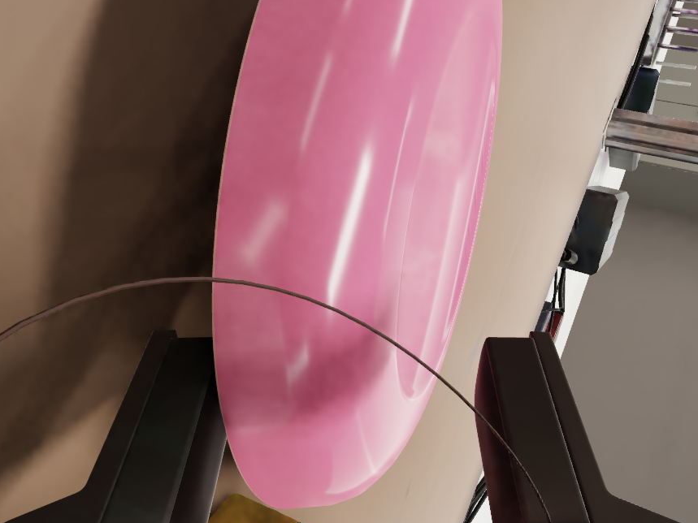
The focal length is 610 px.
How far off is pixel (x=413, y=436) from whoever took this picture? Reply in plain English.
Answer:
The depth is 39.0 cm.
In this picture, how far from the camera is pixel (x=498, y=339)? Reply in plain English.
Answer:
Close to 12.8 cm.
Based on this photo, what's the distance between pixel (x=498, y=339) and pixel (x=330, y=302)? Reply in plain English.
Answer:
My estimate is 3.9 cm.
